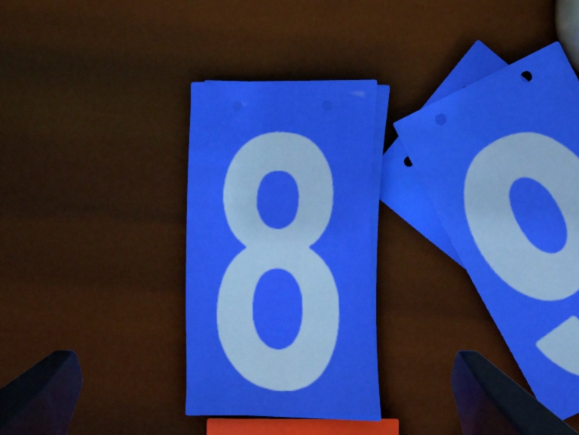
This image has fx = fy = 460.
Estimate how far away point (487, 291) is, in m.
0.194
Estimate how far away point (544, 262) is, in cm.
19.4
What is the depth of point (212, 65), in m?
0.205
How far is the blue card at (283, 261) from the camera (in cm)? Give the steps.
Physical size ≈ 13.9 cm
Endpoints: (283, 80), (283, 415)
Size in the image = 415 − 80 = 335 px
Distance from the camera = focal length × physical size ÷ size in the image = 460 × 13.9 ÷ 335 = 19.1 cm
